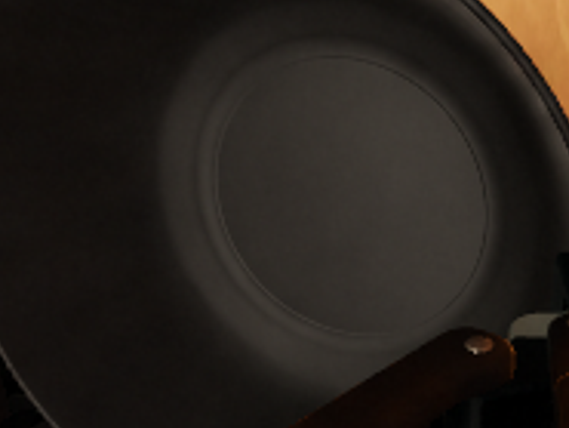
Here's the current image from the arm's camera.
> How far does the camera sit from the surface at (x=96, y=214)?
9.4 inches
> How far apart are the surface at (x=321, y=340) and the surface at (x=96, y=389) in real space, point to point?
2.7 inches
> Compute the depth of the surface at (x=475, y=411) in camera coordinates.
4.5 inches
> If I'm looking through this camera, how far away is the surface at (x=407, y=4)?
7.2 inches
